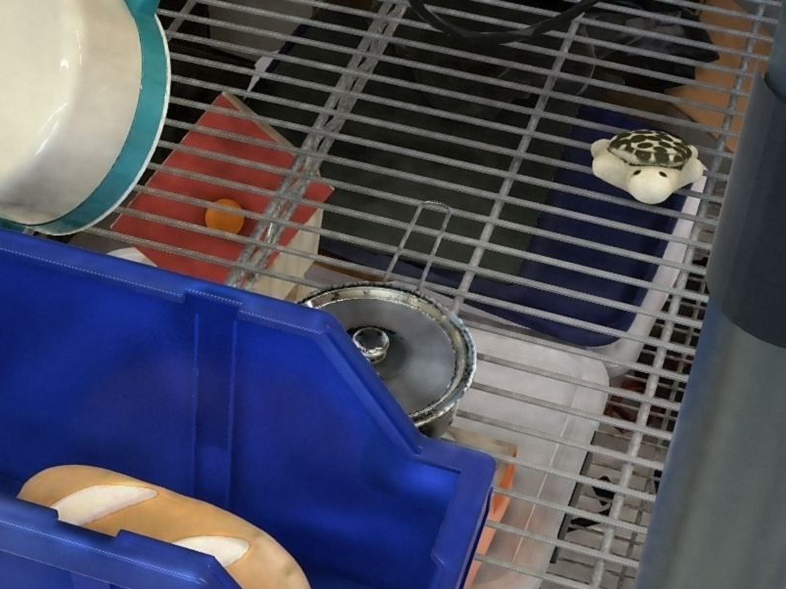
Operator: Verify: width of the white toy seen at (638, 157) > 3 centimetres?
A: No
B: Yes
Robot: B
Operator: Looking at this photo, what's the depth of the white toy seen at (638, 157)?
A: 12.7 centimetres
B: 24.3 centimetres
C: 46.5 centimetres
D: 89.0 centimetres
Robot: D
